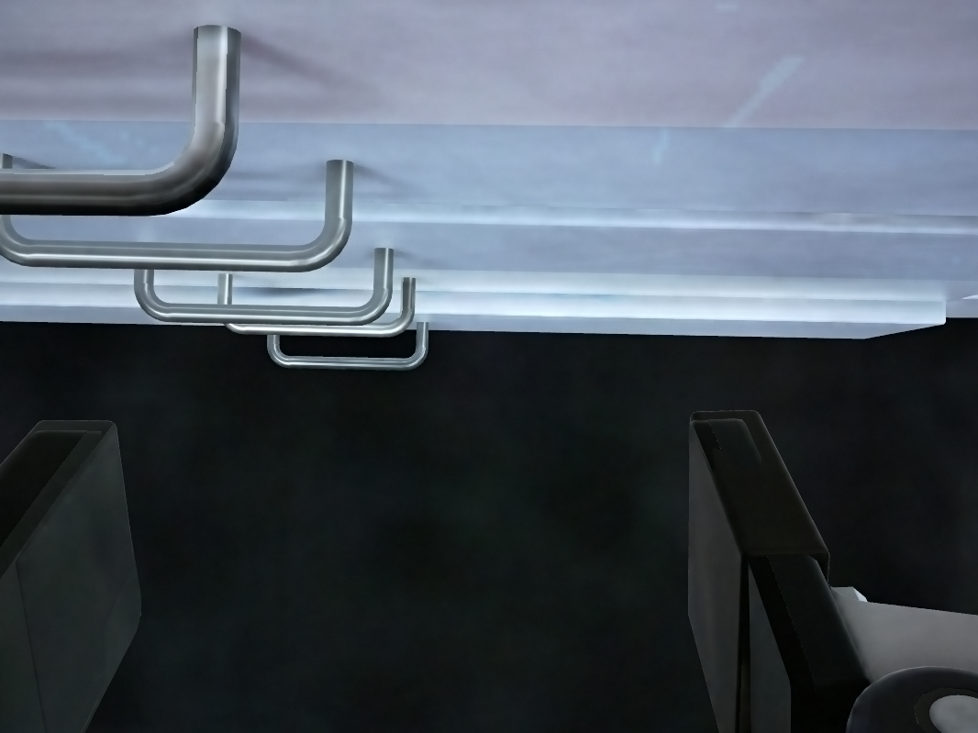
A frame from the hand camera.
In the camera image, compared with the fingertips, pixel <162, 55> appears higher.
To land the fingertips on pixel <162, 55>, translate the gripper 2.1 inches to the left, 1.1 inches up and 4.8 inches forward.
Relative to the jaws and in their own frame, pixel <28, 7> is 2.7 inches to the left, 1.5 inches up and 3.8 inches forward.
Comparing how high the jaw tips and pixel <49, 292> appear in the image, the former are lower.
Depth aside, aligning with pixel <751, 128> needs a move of 2.9 inches to the right and 0.0 inches up.
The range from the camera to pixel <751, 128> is 11.1 inches.
